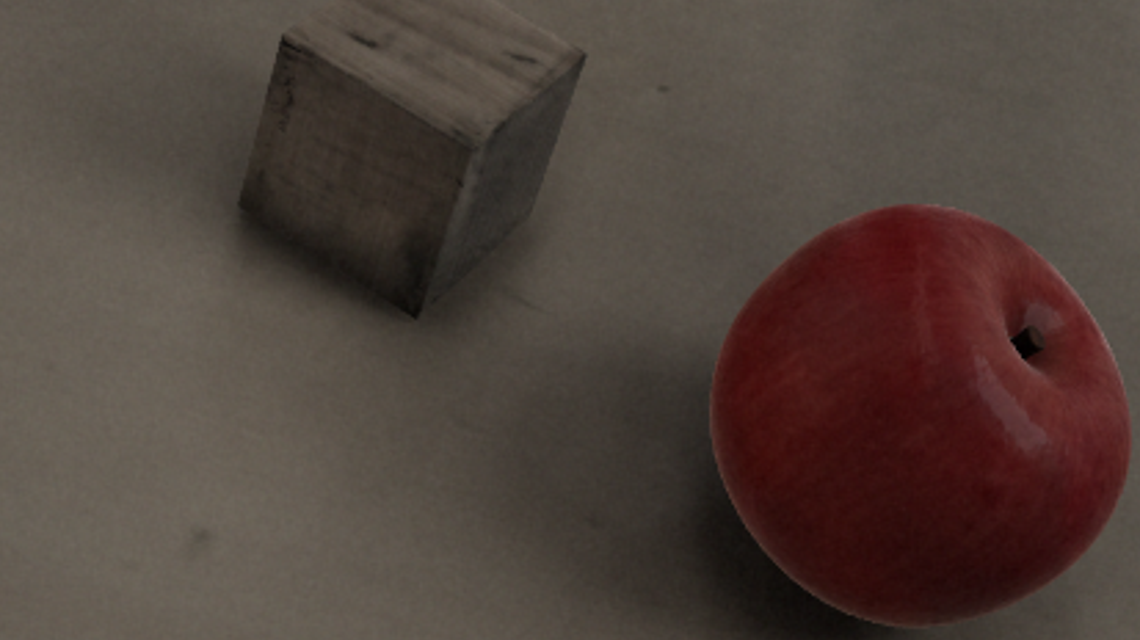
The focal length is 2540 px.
Not the length, the width: how wide is the red toy apple in cm? Answer in a sentence. I'd say 7.8cm.
Give me the depth of the plain wooden cube. I need it in cm. Tell me briefly. Looks like 51.3cm.
What distance separates the red toy apple from the camera in cm? Tell me briefly. About 46.0cm from the camera.
Distance, the red toy apple @ (862, 412) to the plain wooden cube @ (431, 111) in cm? Tell me briefly. Straight line: 11.1cm.
